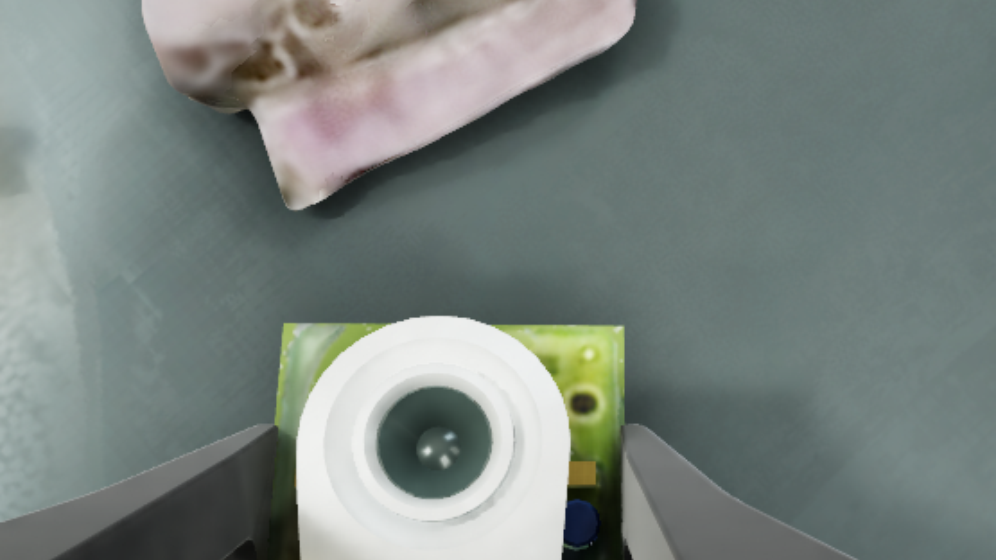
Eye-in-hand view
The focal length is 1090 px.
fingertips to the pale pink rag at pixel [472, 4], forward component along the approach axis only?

About 0.059 m

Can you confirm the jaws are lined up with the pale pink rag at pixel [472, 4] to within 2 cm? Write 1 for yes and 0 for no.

0

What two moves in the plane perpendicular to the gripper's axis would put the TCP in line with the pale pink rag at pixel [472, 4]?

0.001 m to the left, then 0.044 m up

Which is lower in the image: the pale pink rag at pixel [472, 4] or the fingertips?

The fingertips

